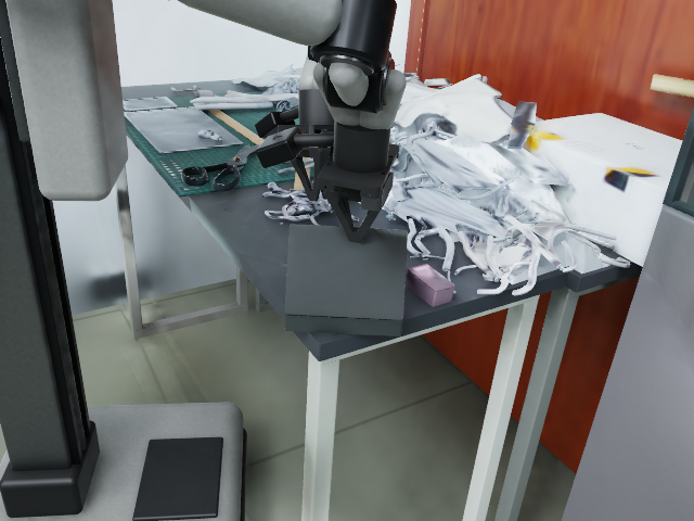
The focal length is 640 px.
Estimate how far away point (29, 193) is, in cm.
89.0
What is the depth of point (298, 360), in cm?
189.1
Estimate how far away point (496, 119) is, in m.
1.108
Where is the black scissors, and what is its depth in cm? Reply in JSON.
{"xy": [229, 169], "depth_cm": 113.1}
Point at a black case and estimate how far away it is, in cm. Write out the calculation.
Pixel: (347, 283)
Edge pixels: (286, 277), (405, 283)
Apparent size = √((405 − 286)² + (283 − 277)²) = 119 px
Real size ≈ 13.5 cm
Distance = focal length × real size ÷ apparent size = 640 × 13.5 ÷ 119 = 72.6 cm
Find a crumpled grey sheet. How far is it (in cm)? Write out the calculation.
Pixel: (439, 215)
Edge pixels: (402, 200), (499, 223)
Apparent size = √((499 − 402)² + (223 − 200)²) = 100 px
Real size ≈ 15.4 cm
Distance = focal length × real size ÷ apparent size = 640 × 15.4 ÷ 100 = 98.6 cm
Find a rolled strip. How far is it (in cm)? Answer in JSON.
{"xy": [465, 243], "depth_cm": 94.6}
